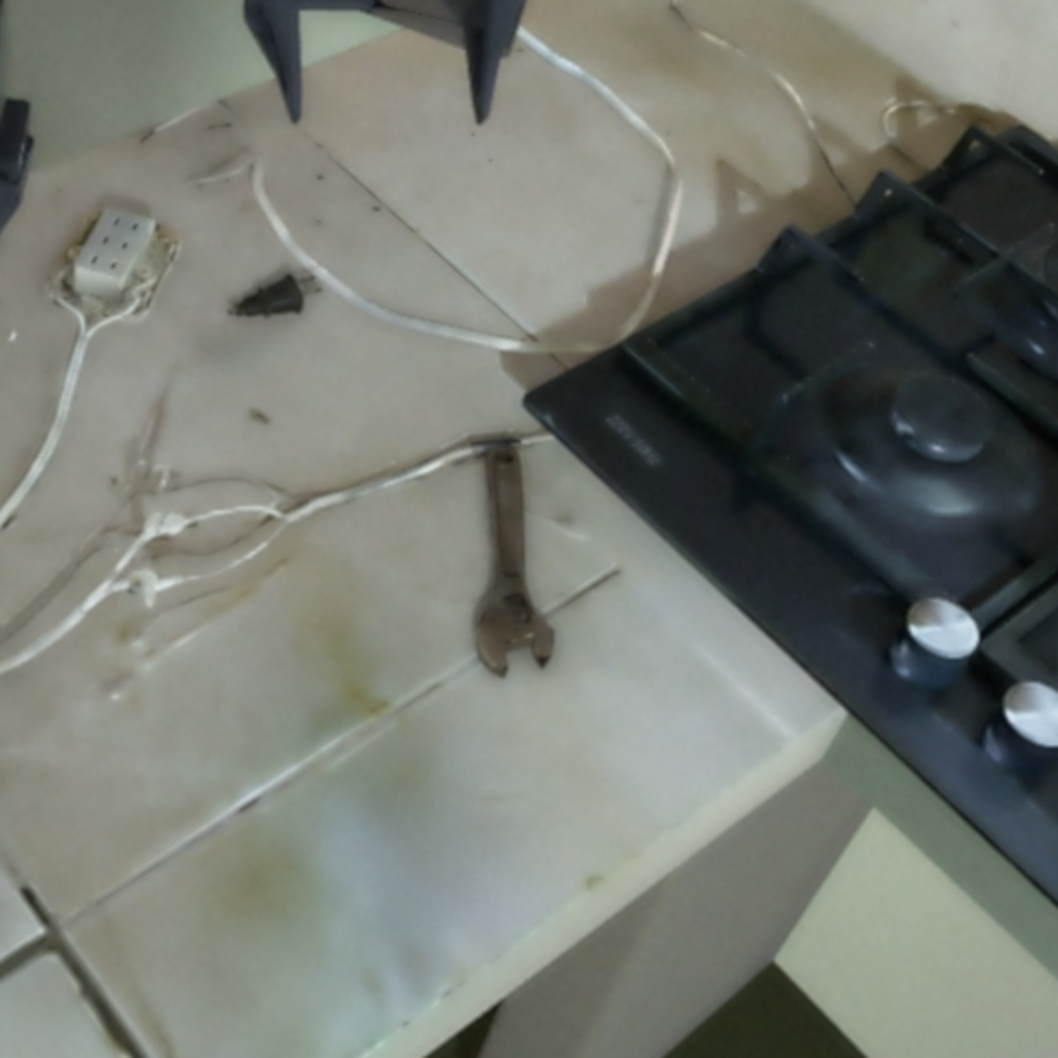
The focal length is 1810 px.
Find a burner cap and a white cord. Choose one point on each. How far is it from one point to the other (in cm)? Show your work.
Burner cap: at (944, 416), depth ≈ 110.6 cm
White cord: at (136, 582), depth ≈ 99.8 cm
Difference across the image ≈ 49.0 cm
Depth difference = 110.6 - 99.8 = 10.8 cm
Straight-line distance = sqrt(difference across the image^2 + depth difference^2) = sqrt(49.0^2 + 10.8^2) = 50.2 cm
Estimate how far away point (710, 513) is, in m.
1.07
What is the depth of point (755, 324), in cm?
119.7
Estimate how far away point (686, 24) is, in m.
1.50
